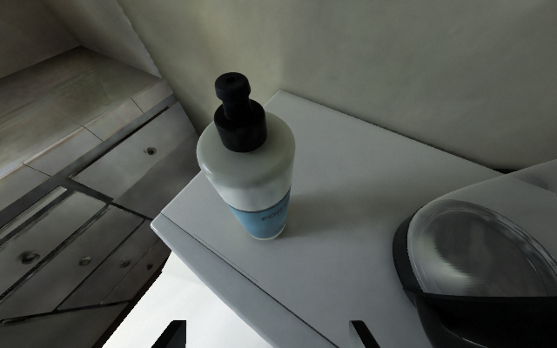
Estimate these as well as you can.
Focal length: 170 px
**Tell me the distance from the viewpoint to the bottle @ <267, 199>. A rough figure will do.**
0.11 metres

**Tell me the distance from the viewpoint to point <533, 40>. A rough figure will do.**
0.19 metres

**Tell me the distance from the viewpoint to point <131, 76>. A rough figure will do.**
0.64 metres

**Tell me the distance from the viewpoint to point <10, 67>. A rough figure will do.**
0.64 metres

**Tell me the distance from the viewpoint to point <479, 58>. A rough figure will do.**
0.22 metres

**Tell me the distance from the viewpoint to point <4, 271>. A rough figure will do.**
0.50 metres

